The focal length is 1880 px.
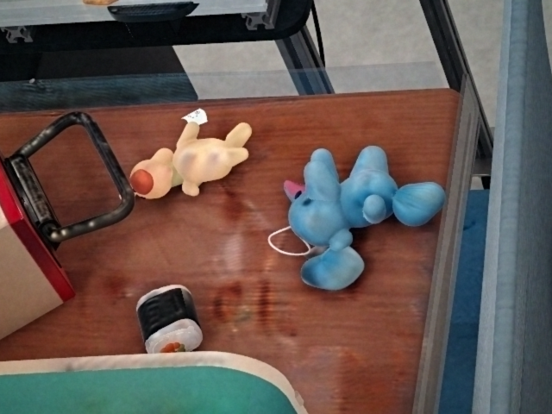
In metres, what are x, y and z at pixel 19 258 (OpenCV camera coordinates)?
(-0.150, 0.030, 1.094)

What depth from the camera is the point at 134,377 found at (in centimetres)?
89.9

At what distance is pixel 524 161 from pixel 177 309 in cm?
22.6

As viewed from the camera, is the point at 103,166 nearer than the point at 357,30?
Yes

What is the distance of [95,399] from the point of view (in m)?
0.90

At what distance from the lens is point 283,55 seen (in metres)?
1.32

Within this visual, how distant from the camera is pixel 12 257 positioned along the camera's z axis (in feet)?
3.58

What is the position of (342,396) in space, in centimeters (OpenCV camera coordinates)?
(3.7, 10.5, 103.9)

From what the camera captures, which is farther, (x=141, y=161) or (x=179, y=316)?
(x=141, y=161)

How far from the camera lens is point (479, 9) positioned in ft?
6.78

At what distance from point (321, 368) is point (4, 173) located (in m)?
0.23

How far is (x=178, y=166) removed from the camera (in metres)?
1.15

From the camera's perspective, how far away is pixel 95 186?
118.5 centimetres

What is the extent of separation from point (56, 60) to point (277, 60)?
1.889 ft

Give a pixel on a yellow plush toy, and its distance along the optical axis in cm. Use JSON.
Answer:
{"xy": [176, 170], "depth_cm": 115.0}

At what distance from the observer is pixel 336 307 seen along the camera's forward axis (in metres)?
1.08

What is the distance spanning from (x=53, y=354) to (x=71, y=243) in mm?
81

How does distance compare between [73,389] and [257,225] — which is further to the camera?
[257,225]
